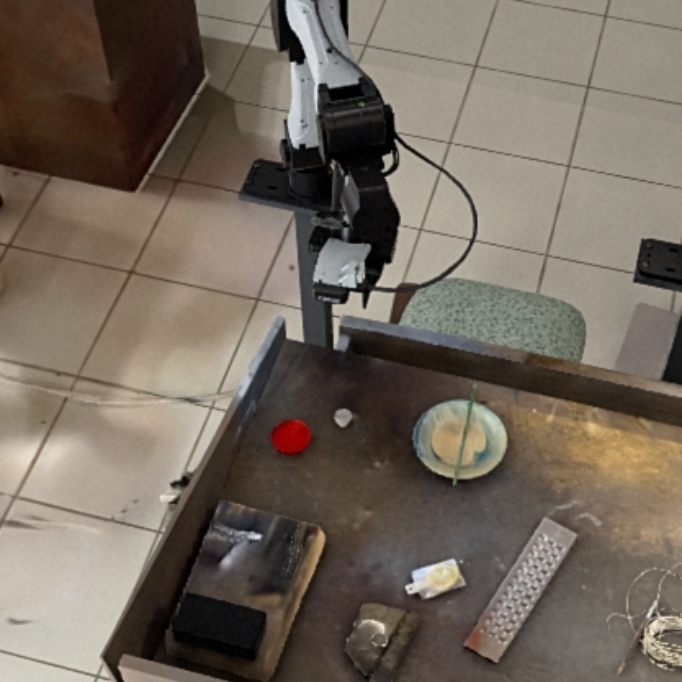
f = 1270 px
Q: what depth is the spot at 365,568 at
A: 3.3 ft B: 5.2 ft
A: B
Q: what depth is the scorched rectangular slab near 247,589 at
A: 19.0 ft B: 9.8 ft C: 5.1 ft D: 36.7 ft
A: C
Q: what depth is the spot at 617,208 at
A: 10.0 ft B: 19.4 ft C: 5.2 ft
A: A
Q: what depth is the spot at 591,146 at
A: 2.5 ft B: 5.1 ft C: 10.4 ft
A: C
